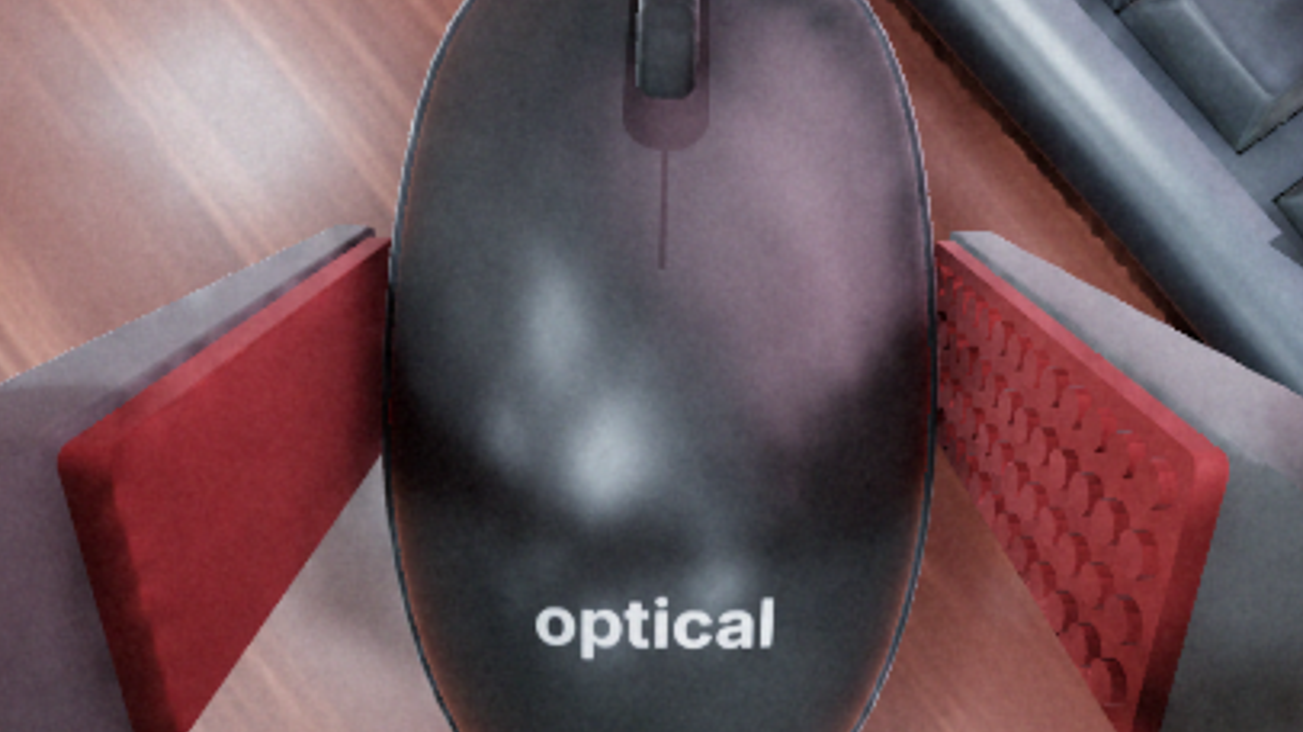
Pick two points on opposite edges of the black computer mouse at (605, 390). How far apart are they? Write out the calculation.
Real size ≈ 5.6 cm
Opposite edges: (382, 390), (940, 390)
Size in the image = 940 - 382 = 558 px
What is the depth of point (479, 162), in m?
0.086
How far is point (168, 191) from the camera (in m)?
0.125
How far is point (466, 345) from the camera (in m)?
0.082
